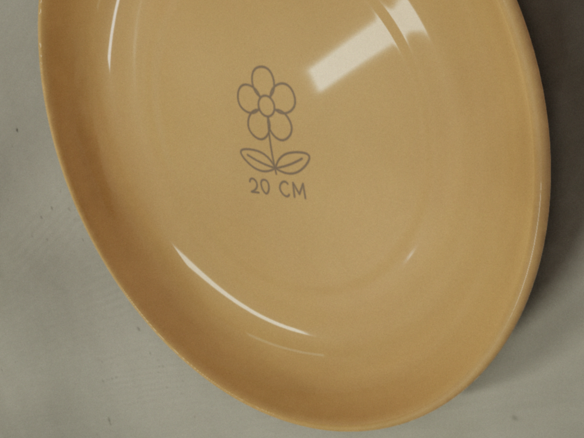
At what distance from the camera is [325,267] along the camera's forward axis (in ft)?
0.706

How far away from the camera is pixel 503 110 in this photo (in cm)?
15.1

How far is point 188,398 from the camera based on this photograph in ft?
1.038

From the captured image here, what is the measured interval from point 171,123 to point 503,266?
0.141 metres

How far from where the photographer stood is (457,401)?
0.673ft

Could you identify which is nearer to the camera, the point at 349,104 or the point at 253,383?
the point at 349,104

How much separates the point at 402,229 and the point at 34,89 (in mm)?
214

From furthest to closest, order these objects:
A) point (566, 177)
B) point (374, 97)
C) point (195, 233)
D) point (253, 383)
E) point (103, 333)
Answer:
point (103, 333) → point (195, 233) → point (253, 383) → point (374, 97) → point (566, 177)

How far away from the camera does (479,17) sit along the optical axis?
146mm

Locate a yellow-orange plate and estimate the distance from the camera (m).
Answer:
(333, 251), 0.210 m

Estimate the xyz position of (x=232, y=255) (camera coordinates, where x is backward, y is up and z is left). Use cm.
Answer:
(-24.5, -1.5, 2.4)

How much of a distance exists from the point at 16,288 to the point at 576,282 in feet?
1.186

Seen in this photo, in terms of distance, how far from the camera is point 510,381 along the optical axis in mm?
189

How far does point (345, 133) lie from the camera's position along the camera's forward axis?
7.45 inches

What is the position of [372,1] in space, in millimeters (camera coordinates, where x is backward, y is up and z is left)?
(-168, 61, -22)

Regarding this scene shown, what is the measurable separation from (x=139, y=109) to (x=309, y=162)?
8.7cm

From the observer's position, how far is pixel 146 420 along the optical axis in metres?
0.355

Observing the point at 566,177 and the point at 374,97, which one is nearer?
the point at 566,177
